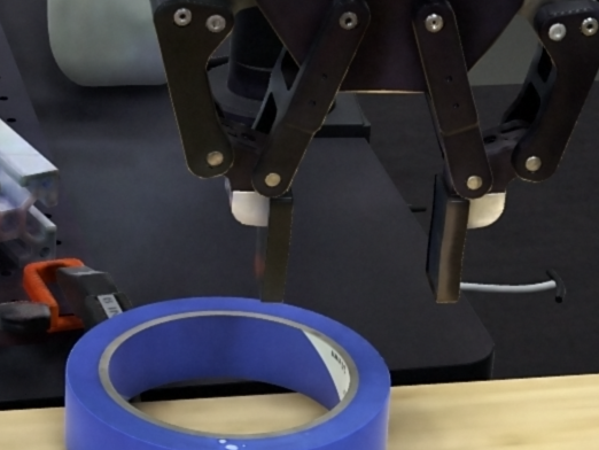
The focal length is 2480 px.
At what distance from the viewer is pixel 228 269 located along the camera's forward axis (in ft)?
3.58

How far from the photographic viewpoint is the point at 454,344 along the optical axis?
104.2cm

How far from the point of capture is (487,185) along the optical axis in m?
0.76

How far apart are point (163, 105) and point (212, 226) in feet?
0.44

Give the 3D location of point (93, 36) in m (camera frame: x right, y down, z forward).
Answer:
(-0.101, -0.093, 1.225)

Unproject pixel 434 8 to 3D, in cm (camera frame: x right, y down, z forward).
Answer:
(3.9, -6.3, 72.4)

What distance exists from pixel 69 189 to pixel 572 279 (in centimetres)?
157.5

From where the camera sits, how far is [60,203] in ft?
3.64

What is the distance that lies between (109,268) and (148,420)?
1.100 feet

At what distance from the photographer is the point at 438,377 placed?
3.371 ft

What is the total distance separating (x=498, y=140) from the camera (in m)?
0.76

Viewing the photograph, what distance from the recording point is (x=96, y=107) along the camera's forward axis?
1235 mm

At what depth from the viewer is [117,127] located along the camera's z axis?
3.986 ft

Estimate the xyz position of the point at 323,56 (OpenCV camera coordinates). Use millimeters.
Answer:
(7, -49, 726)

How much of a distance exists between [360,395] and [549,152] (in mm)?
97

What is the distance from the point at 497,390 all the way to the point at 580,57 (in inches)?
5.55

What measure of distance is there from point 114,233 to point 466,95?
1.319 feet

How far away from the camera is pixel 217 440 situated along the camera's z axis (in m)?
0.75
